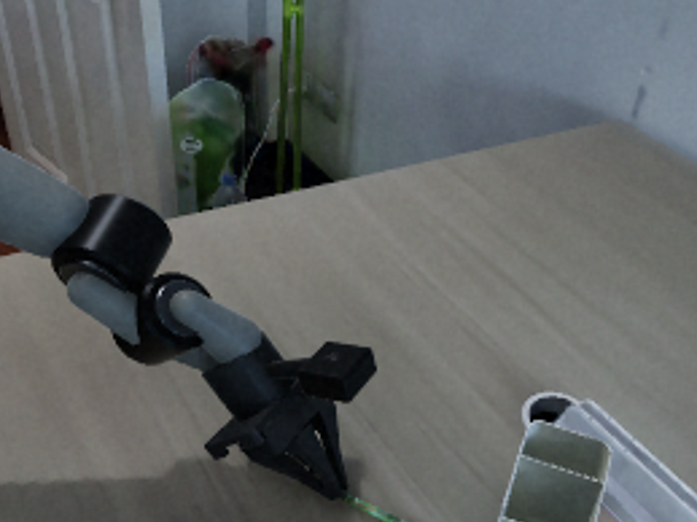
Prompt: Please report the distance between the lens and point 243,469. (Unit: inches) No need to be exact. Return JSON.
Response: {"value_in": 26}

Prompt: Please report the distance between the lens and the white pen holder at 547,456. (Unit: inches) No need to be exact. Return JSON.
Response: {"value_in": 22}

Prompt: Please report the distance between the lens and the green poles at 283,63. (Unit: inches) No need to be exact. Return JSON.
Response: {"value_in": 73}

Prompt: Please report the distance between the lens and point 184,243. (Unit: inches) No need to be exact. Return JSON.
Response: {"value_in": 36}

